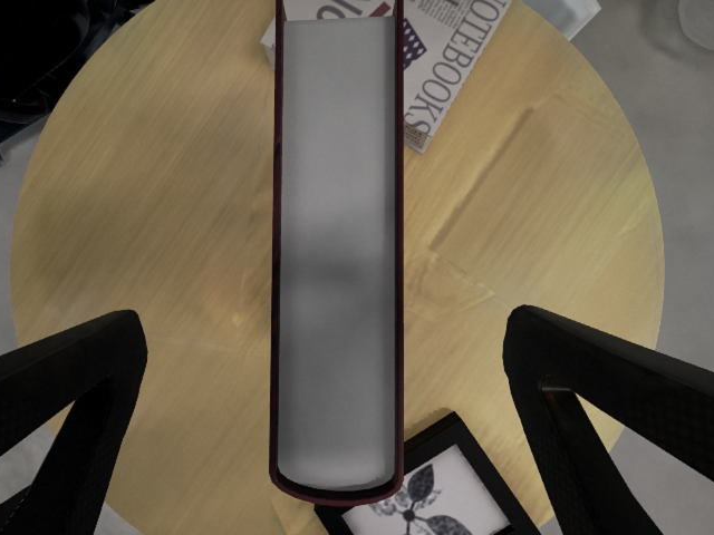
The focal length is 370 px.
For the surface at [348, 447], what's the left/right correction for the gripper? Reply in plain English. Probably 0.9 cm right.
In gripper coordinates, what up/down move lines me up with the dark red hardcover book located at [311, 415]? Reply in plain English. You'd move 4.8 cm down.
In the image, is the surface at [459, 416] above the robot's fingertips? No.
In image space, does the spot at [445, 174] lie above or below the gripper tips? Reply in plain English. In the photo, the spot at [445, 174] is above the gripper tips.
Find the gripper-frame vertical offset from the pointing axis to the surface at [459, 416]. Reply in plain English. Shift 21.4 cm down.
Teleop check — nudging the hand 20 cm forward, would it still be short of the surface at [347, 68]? no
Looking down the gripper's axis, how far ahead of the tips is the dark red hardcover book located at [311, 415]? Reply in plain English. Something like 1.3 cm.
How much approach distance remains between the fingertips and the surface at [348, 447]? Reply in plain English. 0.7 cm more.
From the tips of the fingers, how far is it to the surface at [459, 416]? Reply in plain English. It's 28.4 cm.
